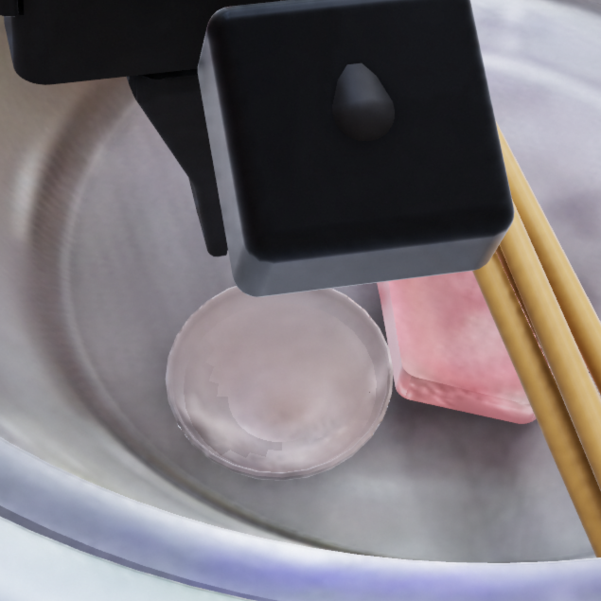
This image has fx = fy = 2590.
Question: Judging from the image, how far is the spoon at x=241, y=389 from the wooden chopstick at x=551, y=323?
Answer: 63 millimeters

Question: For this image, determine the depth of point x=178, y=400.
Answer: 501 millimeters

Question: Looking at this photo, what's the depth of the spoon at x=241, y=389?
Answer: 508 millimeters

